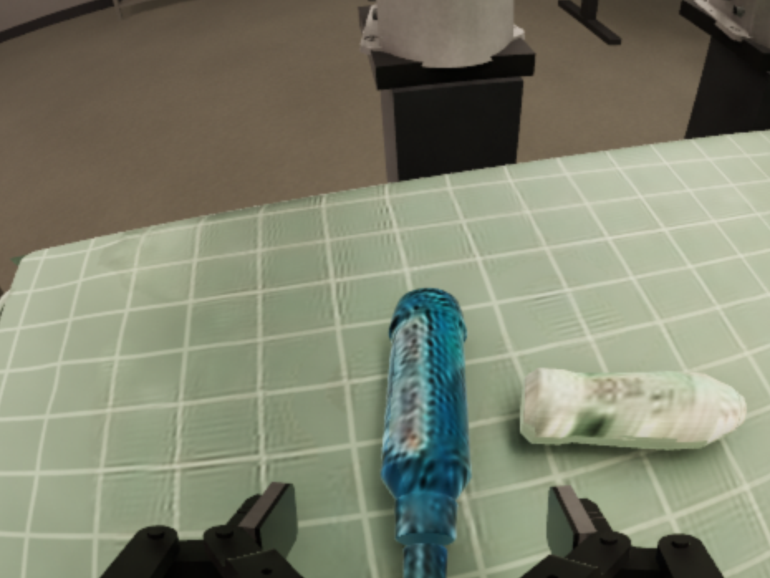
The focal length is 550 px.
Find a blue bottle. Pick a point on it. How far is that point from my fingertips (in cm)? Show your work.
Where the fingertips would meet: pixel (421, 506), depth: about 17.4 cm
Blue bottle: pixel (418, 454), depth: about 22.0 cm
Forward = object depth - fingertip depth = 22.0 - 17.4 = 4.6 cm
Right of the fingertips: about -0.3 cm
Down from the fingertips: about -0.2 cm
Total distance = sqrt(forward^2 + right^2 + down^2) = sqrt(4.6^2 + (-0.3)^2 + (-0.2)^2) = 4.6 cm
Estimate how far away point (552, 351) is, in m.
0.31
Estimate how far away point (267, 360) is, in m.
0.30
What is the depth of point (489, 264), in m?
0.36
